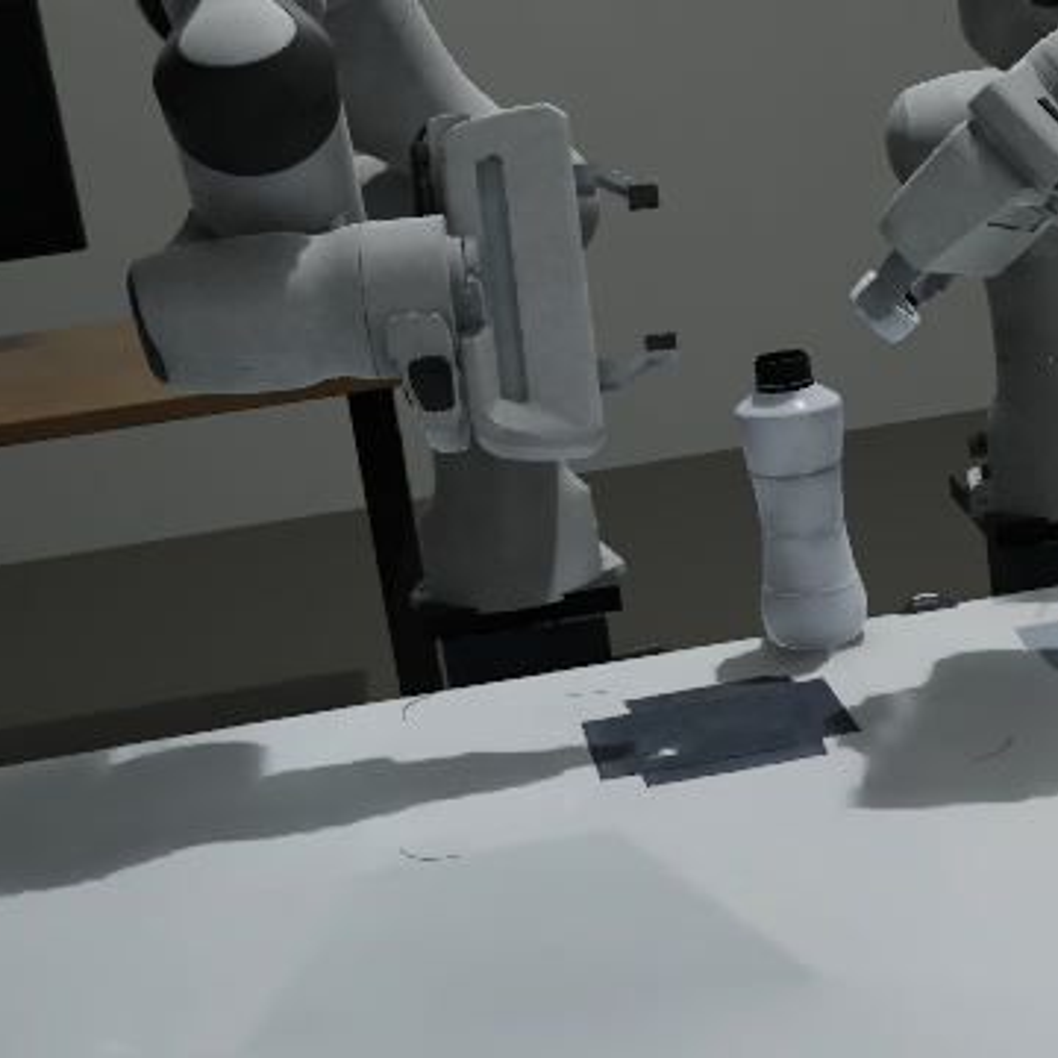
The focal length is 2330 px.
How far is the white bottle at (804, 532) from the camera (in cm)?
143.4
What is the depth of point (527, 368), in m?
1.297
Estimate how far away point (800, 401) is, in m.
1.401
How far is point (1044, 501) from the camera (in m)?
2.032
